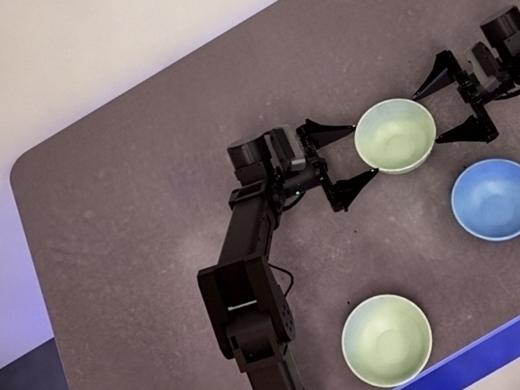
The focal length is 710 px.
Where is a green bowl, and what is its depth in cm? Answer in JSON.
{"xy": [397, 335], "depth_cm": 109.8}
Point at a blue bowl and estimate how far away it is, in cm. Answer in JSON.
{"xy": [510, 205], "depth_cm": 113.7}
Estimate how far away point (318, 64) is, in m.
1.36
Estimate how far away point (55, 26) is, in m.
1.26
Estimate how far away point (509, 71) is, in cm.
108.8
